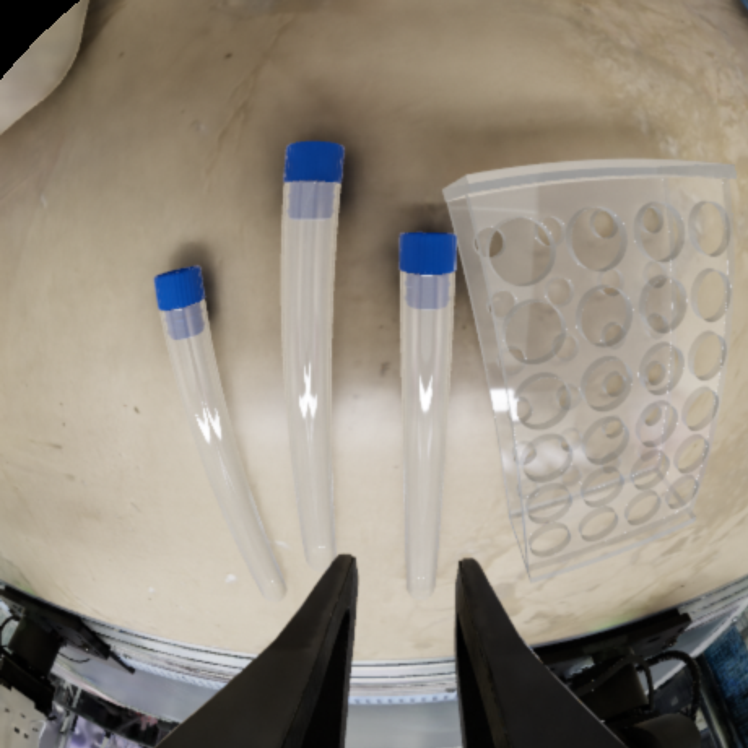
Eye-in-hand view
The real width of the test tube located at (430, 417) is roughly 1.4 cm.
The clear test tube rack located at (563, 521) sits 11.2 cm from the camera.
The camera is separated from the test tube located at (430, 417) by 11.1 cm.
